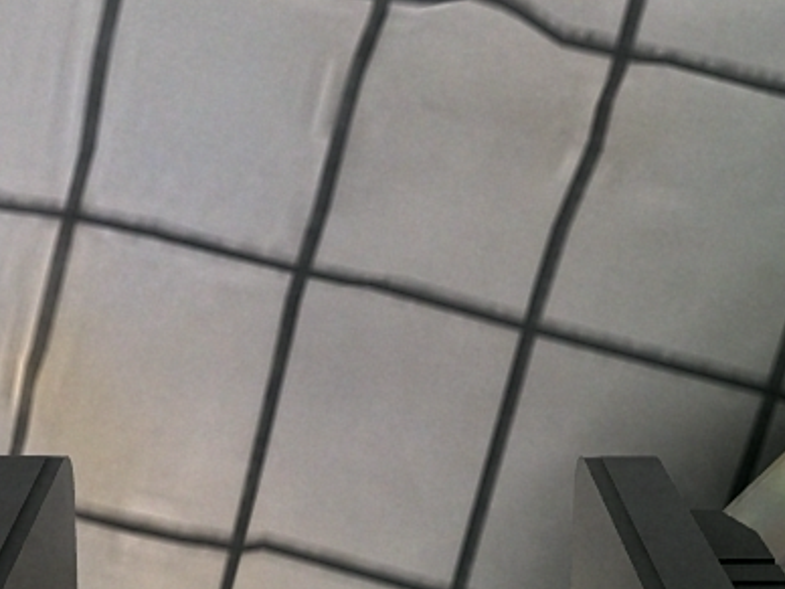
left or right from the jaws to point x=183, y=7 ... Left.
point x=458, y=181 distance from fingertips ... 5 inches.
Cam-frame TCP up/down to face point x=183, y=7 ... Up.
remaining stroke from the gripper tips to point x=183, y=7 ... 5 inches.
